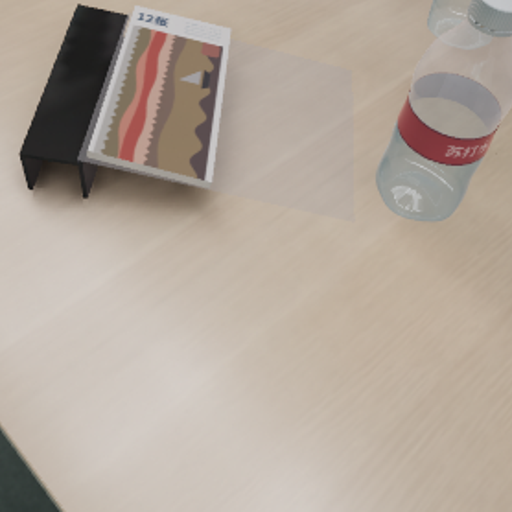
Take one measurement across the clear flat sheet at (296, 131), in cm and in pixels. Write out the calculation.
Real size ~ 10.4 cm
Edges: (221, 114), (353, 144)
Size in the image = sqrt((353 - 221)**2 + (144 - 114)**2) = 135 px
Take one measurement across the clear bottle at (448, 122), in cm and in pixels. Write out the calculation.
Real size ~ 5.8 cm
Edges: (403, 105), (492, 139)
Size in the image = sqrt((492 - 403)**2 + (139 - 105)**2) = 95 px
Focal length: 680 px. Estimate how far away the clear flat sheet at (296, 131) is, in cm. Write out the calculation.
Depth = focal length * real size / size in the image = 680 * 10.4 / 135 = 52.4 cm
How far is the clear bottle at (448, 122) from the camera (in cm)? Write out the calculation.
Depth = focal length * real size / size in the image = 680 * 5.8 / 95 = 41.5 cm
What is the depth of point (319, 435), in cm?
38.0
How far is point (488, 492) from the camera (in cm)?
36.9
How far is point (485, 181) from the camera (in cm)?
51.3
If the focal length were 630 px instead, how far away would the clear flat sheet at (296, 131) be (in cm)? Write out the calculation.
Depth = focal length * real size / size in the image = 630 * 10.4 / 135 = 48.5 cm
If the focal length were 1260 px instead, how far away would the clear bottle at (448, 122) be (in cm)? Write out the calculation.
Depth = focal length * real size / size in the image = 1260 * 5.8 / 95 = 76.9 cm
